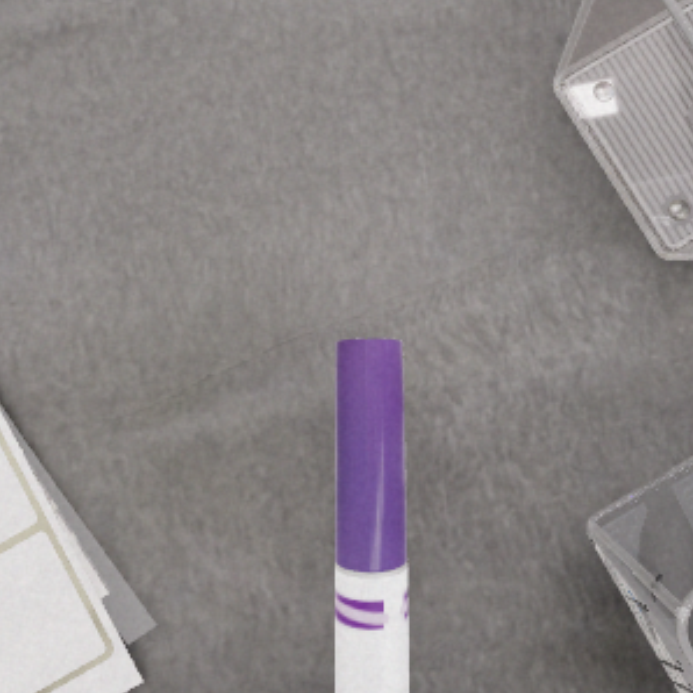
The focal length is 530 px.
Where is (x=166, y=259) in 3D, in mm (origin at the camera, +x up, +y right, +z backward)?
(33, -66, -196)

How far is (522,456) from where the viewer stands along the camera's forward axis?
0.194 metres

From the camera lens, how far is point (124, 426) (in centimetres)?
20.1

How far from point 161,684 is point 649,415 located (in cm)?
19.9

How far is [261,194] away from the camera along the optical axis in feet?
0.641

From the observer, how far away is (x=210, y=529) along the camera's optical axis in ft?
0.651

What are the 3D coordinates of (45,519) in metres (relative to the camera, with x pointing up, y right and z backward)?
(-0.060, -0.105, -0.191)

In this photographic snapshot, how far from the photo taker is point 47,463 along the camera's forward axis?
197mm

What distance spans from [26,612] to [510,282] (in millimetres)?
208

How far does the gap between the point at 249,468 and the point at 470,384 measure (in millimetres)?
86

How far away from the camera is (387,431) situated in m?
0.106

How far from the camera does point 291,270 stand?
0.639 ft

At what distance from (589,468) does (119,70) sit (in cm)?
22.7

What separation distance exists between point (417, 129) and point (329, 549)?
15.8 centimetres

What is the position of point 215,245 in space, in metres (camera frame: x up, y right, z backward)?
(0.038, -0.048, -0.196)

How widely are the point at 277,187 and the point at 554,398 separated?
128mm

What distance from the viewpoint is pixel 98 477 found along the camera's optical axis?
20.0 cm

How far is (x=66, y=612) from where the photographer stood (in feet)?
0.626
